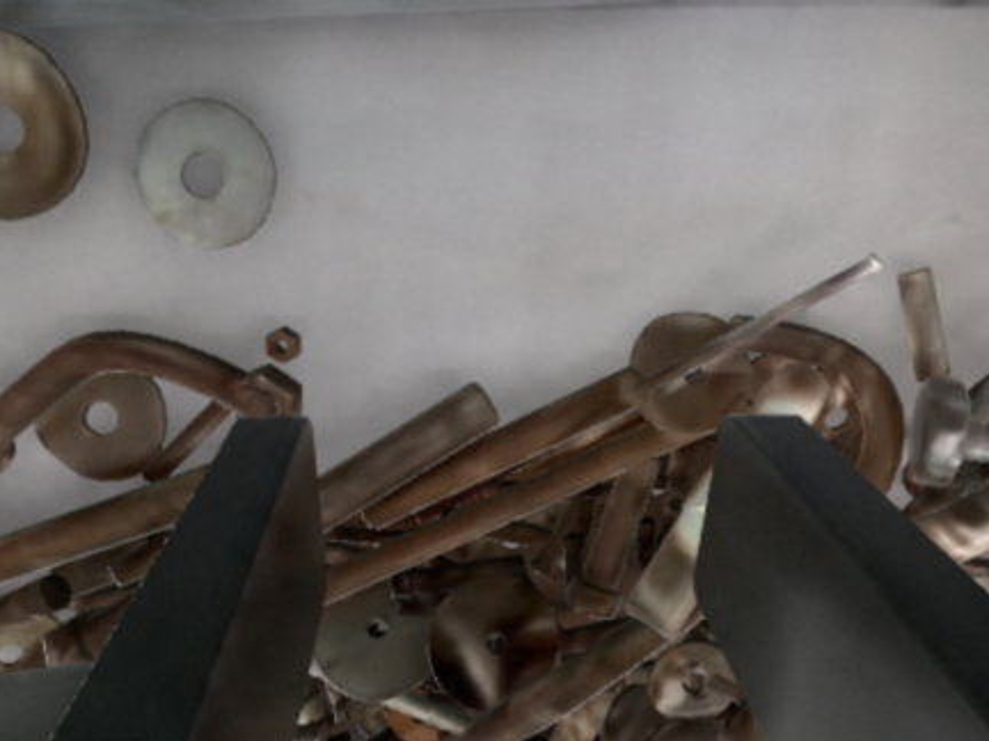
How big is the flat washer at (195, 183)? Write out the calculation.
Real size ≈ 2.7 cm
Edge pixels: (156, 223), (253, 125)
Size in the image = √((253 - 156)² + (223 - 125)²) = 138 px
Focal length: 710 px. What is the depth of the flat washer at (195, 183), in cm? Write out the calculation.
Depth = focal length × real size / size in the image = 710 × 2.7 / 138 = 13.9 cm
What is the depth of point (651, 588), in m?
0.131
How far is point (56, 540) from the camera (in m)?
0.139
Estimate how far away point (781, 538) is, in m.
0.056
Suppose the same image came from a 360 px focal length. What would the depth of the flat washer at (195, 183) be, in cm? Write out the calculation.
Depth = focal length × real size / size in the image = 360 × 2.7 / 138 = 7.0 cm
